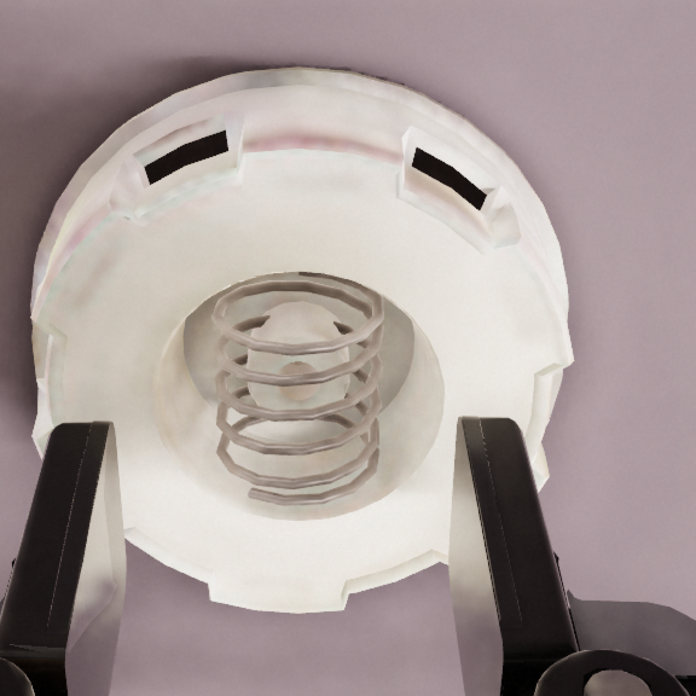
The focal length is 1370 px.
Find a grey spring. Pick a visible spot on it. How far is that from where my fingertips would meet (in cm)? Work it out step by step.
Where the fingertips would meet: pixel (286, 488), depth ≈ 14.7 cm
Grey spring: pixel (274, 482), depth ≈ 15.2 cm
Ahead = object depth - fingertip depth = 15.2 - 14.7 = 0.5 cm
Right of the fingertips ≈ -0.1 cm
Down from the fingertips ≈ 0.0 cm
Total distance = sqrt(ahead^2 + right^2 + down^2) = sqrt(0.5^2 + (-0.1)^2 + 0.0^2) = 0.5 cm
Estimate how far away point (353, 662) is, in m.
0.197
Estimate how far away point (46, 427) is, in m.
0.157
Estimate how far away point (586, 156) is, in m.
0.159
